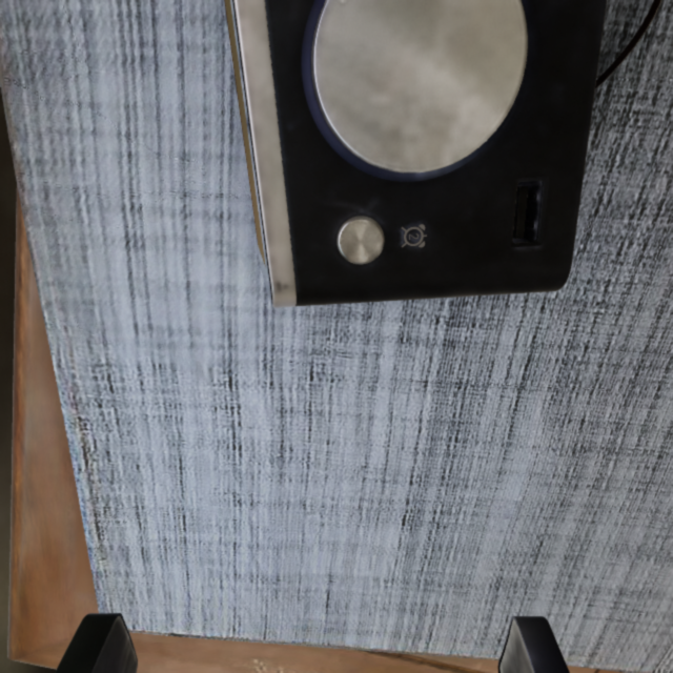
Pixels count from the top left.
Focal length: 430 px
Estimate the camera's range to the power cord near (606, 77). [centimeters] Roughly is fine. 13 cm
Who's farther from the camera here, the spot at (629, 588) or the spot at (158, 344)? the spot at (629, 588)
What's the camera depth reading for the spot at (337, 36) (centimeters)? Roughly is fine. 8 cm
Work out how far the spot at (401, 541) is from the camera's viewpoint. [centimeters] Roughly is fine. 21 cm
quick q: the spot at (445, 43) under 18 cm from the cam? Yes or no? yes
How far away from the viewer does the spot at (412, 320) sit (centimeters)? Roughly is fine. 17 cm
